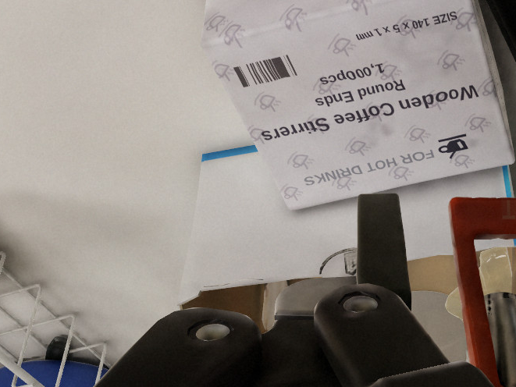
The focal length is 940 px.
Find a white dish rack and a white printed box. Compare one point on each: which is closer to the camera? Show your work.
White dish rack: at (58, 344), depth ~ 80.2 cm
White printed box: at (331, 94), depth ~ 52.5 cm
Compare the depths: 52.5 < 80.2
Answer: white printed box
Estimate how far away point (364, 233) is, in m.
0.146
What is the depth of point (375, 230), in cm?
14.7
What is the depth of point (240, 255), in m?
0.583
